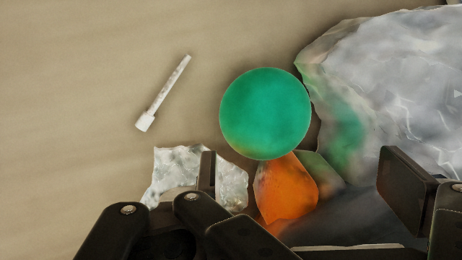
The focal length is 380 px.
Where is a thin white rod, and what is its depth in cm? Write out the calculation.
Pixel: (149, 115)
Edges: (139, 129), (188, 54)
Size in the image = sqrt((188 - 139)^2 + (129 - 54)^2) = 90 px
Physical size ≈ 5.5 cm
Distance = focal length * physical size / size in the image = 380 * 5.5 / 90 = 23.2 cm
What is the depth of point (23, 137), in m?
0.224
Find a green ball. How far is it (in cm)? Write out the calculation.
Pixel: (253, 121)
Edges: (218, 113), (311, 113)
Size in the image = 311 - 218 = 93 px
Physical size ≈ 5.6 cm
Distance = focal length * physical size / size in the image = 380 * 5.6 / 93 = 22.9 cm
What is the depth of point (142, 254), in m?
0.111
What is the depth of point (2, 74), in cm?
20.9
